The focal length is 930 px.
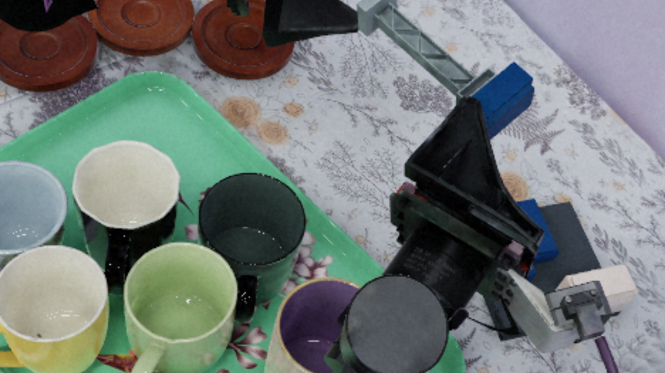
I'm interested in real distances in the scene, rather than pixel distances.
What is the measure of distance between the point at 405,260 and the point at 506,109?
0.441 ft

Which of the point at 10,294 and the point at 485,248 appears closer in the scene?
the point at 485,248

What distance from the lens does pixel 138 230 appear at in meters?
0.742

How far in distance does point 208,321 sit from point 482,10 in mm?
518

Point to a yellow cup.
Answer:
[61, 325]

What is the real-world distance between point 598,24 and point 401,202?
0.521 metres

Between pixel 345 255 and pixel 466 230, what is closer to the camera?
pixel 466 230

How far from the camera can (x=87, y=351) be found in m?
0.728

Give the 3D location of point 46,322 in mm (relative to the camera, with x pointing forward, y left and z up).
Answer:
(794, 239, -114)

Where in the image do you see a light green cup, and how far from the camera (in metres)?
(165,319), 0.814 metres

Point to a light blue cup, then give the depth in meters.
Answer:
[9, 226], 0.815 meters

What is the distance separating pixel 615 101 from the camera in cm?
105.1

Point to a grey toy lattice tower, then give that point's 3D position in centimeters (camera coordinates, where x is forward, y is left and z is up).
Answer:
[446,73], at (67.5, -8.3, 8.3)

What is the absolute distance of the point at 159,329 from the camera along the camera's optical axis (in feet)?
2.650

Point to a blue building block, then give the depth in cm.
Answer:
(499,99), 64.4 cm

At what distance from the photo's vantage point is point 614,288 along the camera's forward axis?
85.1 cm

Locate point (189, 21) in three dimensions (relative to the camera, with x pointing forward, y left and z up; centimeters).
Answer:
(100.3, 15.1, 17.5)

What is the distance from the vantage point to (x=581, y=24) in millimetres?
1040

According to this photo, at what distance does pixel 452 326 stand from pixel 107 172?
15.39 inches

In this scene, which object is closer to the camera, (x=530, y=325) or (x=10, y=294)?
(x=530, y=325)

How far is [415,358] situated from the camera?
499 mm

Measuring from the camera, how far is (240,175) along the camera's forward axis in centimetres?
80.8
